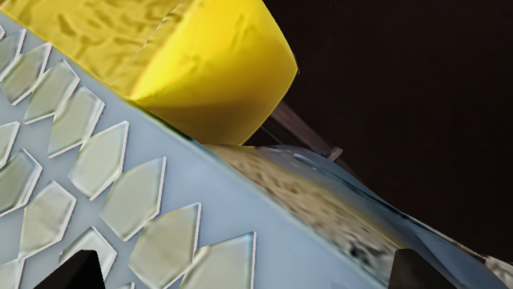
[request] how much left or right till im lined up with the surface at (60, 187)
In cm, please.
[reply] Left by 13.5 cm.
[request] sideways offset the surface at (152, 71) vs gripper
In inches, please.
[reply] Left by 2.8 in.
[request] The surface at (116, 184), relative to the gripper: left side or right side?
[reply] Left.
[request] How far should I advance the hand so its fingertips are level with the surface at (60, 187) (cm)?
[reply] Approximately 22.2 cm.
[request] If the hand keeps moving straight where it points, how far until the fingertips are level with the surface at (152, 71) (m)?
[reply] Approximately 0.273 m.
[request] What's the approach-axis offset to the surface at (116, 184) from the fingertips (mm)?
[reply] Approximately 206 mm.
